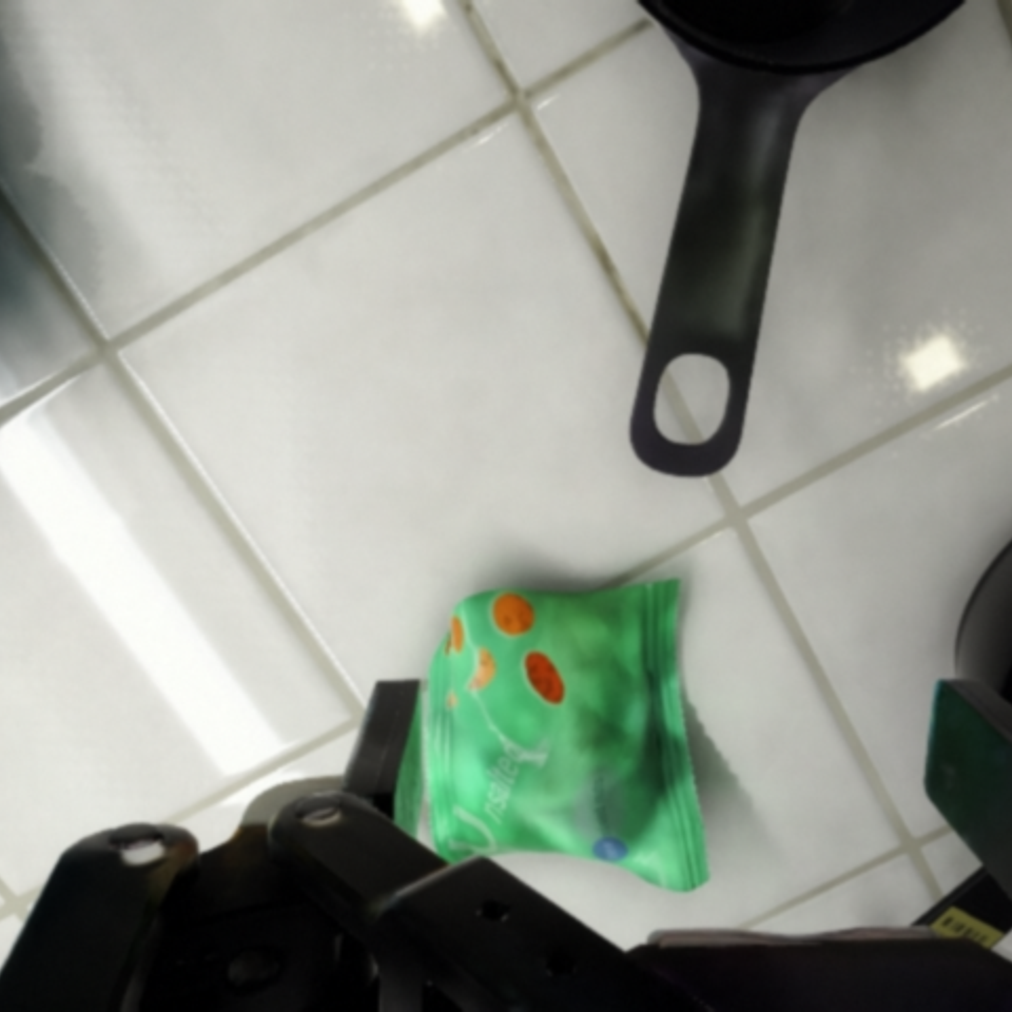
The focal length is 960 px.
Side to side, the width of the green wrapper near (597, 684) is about 0.067 m.
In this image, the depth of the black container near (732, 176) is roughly 0.175 m.
